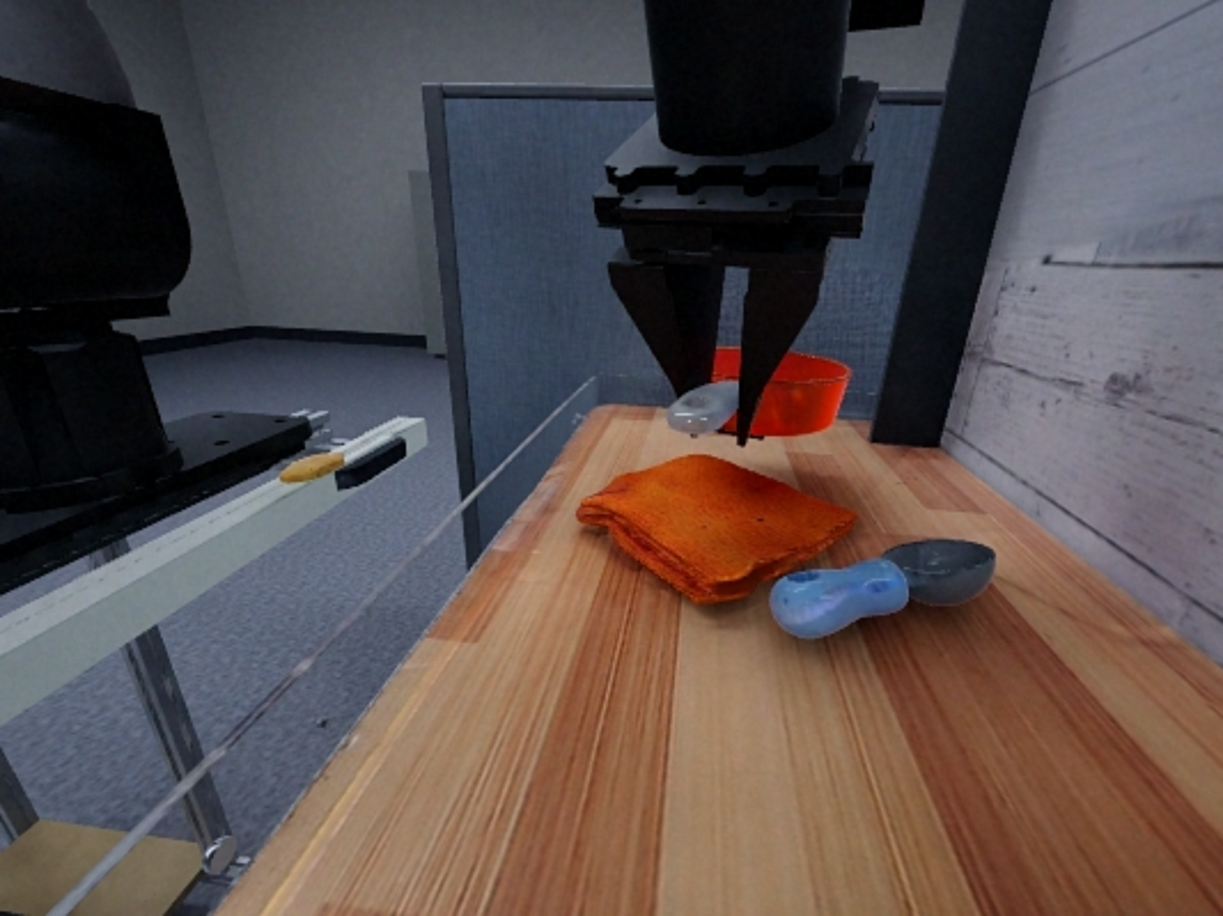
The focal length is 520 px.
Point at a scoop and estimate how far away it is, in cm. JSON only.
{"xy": [808, 598], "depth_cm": 15.7}
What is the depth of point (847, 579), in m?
0.17
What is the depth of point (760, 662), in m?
0.16
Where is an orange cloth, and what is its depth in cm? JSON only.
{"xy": [659, 522], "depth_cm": 21.8}
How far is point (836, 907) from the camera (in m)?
0.10
